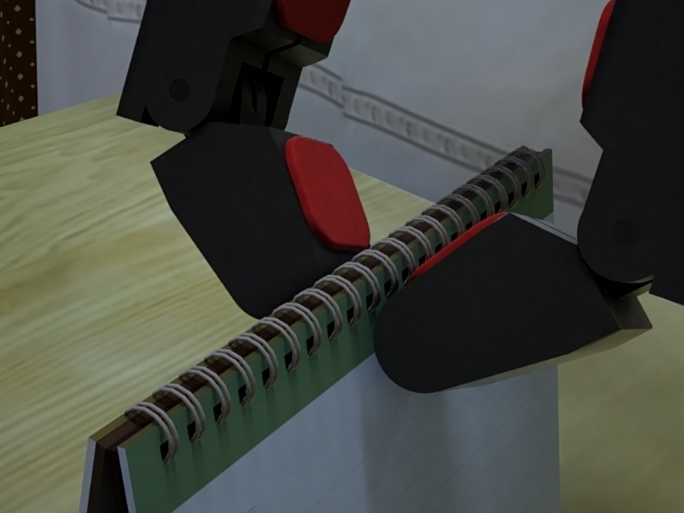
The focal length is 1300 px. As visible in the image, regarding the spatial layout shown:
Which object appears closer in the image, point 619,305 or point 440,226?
point 619,305

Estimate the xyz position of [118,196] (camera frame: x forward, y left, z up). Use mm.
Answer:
(780, 135, 36)

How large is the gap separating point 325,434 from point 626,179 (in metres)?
0.09

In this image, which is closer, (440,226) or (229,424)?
(229,424)

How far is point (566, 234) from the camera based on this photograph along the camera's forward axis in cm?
30.8

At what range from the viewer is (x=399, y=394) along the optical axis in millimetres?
332

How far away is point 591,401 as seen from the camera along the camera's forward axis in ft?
2.04

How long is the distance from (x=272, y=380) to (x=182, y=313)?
0.39 meters

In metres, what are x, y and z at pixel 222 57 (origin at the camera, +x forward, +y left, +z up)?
(0.324, 0.030, 0.050)

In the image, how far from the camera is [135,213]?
761 mm

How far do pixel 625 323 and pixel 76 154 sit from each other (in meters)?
0.59

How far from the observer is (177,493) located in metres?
0.26

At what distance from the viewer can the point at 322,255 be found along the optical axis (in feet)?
1.04

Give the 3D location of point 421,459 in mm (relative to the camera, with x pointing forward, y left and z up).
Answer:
(348, -21, -54)

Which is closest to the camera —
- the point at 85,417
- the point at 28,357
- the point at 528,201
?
the point at 528,201

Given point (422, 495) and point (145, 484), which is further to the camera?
point (422, 495)

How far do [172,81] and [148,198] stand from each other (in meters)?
0.46

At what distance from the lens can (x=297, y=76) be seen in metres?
0.36

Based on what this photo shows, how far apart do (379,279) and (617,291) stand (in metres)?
0.06

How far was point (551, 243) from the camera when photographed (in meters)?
0.29

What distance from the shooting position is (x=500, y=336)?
0.961 feet

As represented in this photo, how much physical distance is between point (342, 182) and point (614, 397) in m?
0.33

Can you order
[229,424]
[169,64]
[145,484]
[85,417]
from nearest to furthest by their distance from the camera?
1. [145,484]
2. [229,424]
3. [169,64]
4. [85,417]
